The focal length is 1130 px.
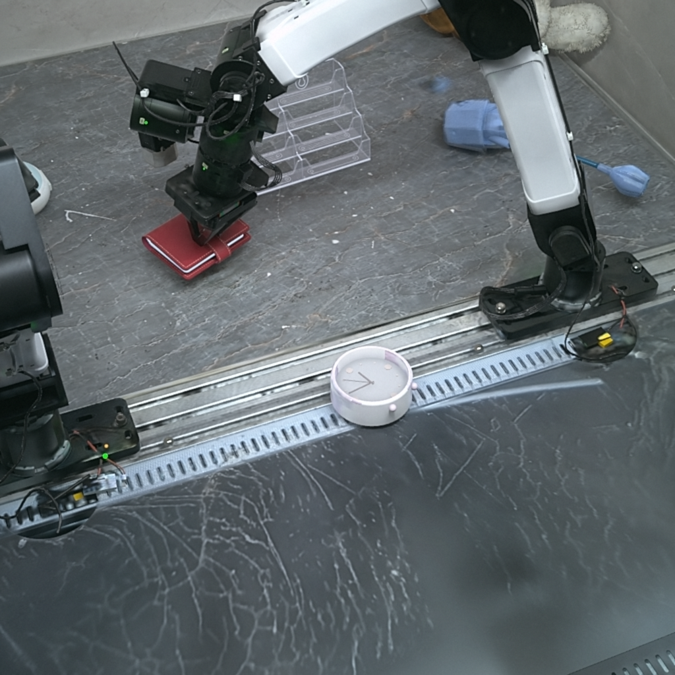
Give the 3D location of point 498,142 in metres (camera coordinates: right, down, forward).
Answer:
(0.208, -0.253, 1.468)

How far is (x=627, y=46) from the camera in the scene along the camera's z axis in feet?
5.32

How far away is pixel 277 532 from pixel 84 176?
24.65 inches

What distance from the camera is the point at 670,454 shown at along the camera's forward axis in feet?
3.74

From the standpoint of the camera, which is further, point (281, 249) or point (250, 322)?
point (281, 249)

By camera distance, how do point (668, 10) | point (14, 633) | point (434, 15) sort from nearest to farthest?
point (14, 633) → point (668, 10) → point (434, 15)

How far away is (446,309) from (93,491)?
449mm

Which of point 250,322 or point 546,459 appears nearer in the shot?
point 546,459

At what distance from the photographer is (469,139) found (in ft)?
4.86

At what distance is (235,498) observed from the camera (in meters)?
1.10

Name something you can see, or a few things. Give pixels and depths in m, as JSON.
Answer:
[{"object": "round clock", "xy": [384, 387], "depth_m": 1.171}, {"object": "white teddy bear", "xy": [574, 25], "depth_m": 1.616}]

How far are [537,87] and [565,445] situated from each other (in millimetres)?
357

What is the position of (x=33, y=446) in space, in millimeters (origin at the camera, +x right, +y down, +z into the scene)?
(-290, 104, 1080)

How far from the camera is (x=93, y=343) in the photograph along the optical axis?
125.7 cm

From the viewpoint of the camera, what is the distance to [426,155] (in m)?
1.51

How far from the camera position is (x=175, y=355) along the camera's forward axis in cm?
124.4

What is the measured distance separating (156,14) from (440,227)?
2.110ft

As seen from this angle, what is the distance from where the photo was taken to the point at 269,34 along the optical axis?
3.503 ft
